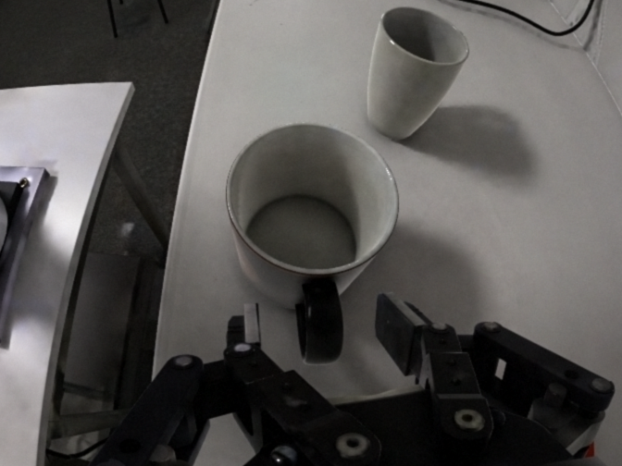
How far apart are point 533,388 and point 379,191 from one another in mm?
139

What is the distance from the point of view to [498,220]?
0.307m

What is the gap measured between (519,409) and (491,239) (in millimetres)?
217

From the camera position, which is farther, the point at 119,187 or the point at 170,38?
the point at 170,38

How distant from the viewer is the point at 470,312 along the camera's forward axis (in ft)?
0.889

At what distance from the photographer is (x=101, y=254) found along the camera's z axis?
3.211 feet

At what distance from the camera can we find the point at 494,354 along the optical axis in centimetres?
11.3

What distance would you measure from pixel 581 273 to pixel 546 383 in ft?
0.914

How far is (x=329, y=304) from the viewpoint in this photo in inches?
7.01

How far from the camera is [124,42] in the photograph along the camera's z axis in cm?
155.4

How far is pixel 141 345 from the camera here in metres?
0.892

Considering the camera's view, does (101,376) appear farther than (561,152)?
Yes

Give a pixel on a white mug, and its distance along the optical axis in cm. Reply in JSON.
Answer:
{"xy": [421, 49], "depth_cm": 28.8}

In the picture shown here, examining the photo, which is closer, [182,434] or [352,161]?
[182,434]

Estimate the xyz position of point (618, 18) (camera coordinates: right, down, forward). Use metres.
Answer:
(0.480, -0.305, 0.372)

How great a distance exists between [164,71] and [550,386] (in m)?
1.750

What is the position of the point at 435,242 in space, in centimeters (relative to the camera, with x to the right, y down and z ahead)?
(9.9, 0.8, 29.1)

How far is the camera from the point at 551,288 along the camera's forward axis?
28.7 cm
